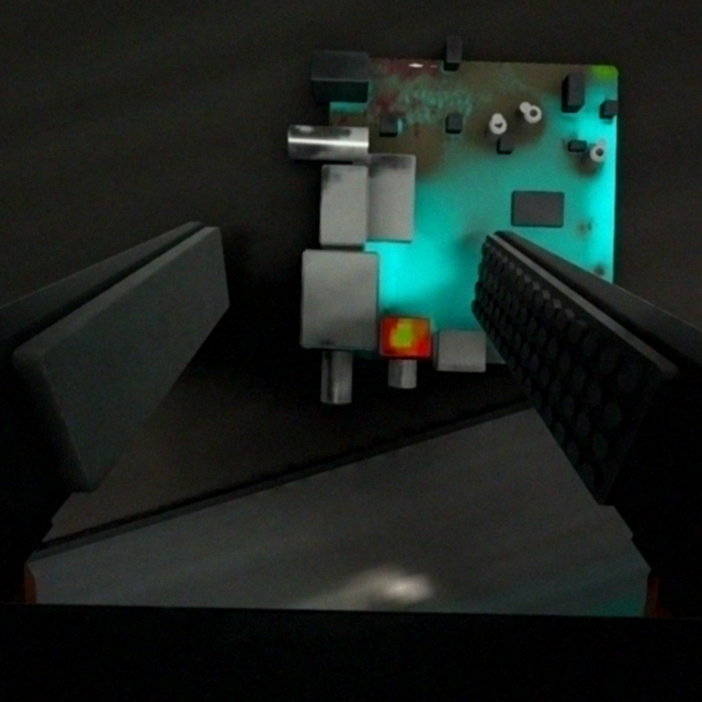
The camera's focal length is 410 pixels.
Q: I want to know how far the green circuit board at x=425, y=121 is from the camera.
A: 12.5cm
Q: For my depth test, please say which of the spot at x=563, y=23 and the spot at x=499, y=349 is the farther object.
A: the spot at x=563, y=23
Q: Work out how far the spot at x=637, y=289 is from the camera's viewpoint.
A: 12.7cm
